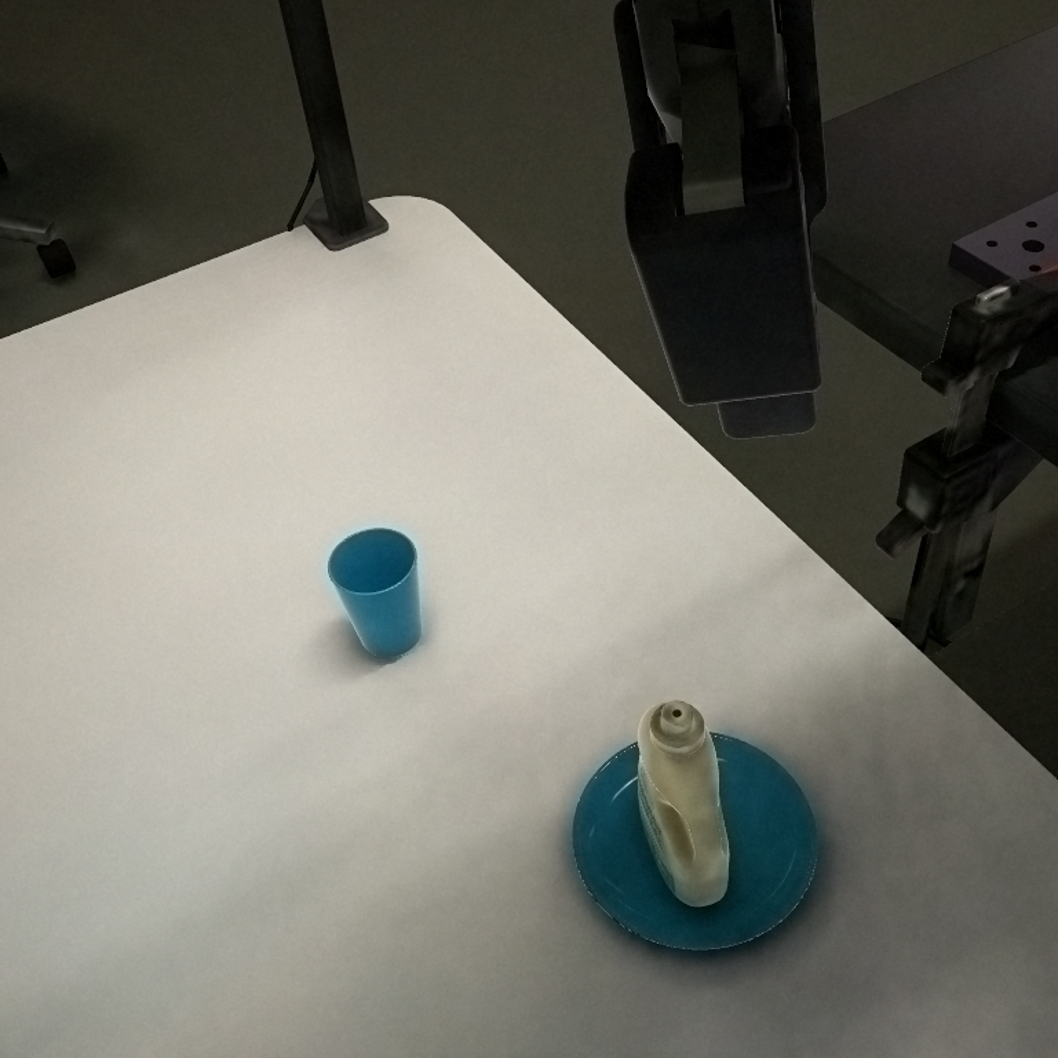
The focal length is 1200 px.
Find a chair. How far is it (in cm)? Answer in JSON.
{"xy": [33, 230], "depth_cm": 196.7}
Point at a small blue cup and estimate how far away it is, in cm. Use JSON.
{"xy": [361, 579], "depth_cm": 57.8}
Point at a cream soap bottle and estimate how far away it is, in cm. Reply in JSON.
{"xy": [700, 865], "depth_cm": 43.8}
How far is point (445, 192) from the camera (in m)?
2.105
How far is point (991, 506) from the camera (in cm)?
56.9
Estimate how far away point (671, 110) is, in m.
0.199
